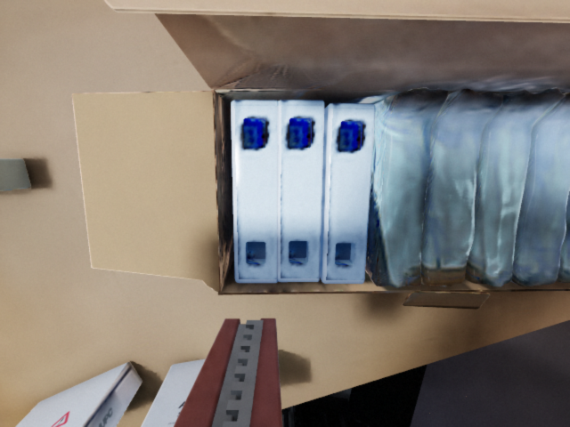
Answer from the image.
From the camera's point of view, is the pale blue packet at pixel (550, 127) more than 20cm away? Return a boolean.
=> false
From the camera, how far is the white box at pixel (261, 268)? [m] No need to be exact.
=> about 0.14m
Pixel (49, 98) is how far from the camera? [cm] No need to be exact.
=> about 21cm
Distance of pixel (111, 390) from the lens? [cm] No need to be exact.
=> about 22cm
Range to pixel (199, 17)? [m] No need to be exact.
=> about 0.07m
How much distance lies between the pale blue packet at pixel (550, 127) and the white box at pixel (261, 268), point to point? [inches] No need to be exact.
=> about 6in
